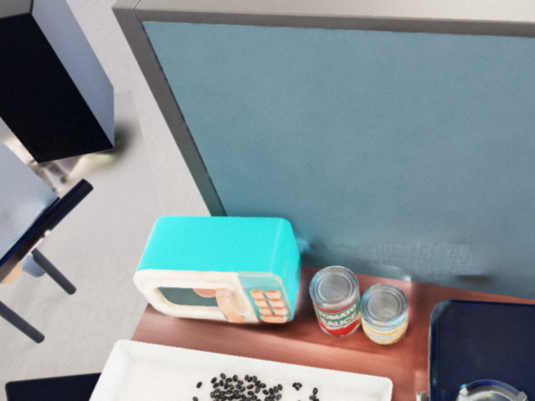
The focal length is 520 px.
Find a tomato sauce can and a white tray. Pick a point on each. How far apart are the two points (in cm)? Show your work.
Tomato sauce can: pixel (331, 298), depth ≈ 67.6 cm
White tray: pixel (184, 367), depth ≈ 72.1 cm
Difference in the image plane ≈ 22.8 cm
Depth difference = 72.1 - 67.6 = 4.5 cm
Distance = √(difference in the image plane² + depth difference²) = √(22.8² + 4.5²) = 23.2 cm
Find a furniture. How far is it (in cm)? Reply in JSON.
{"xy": [12, 267], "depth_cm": 103.0}
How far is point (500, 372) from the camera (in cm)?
60.9
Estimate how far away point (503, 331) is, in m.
0.64
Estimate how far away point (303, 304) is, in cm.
76.5
